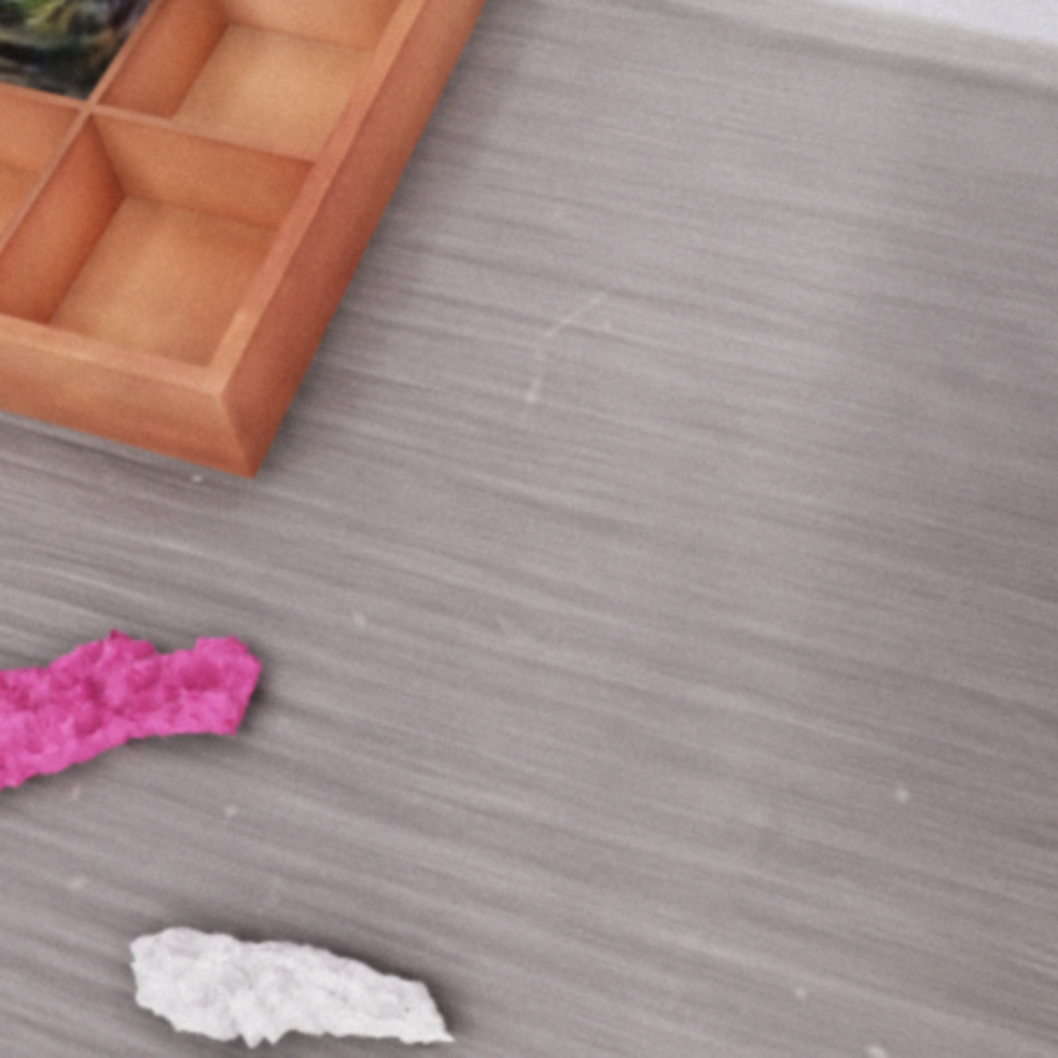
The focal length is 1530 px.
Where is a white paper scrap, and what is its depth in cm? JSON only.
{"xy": [269, 979], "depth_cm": 36.5}
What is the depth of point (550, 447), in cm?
46.4
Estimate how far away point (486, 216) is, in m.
0.515
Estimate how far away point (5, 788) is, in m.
0.415
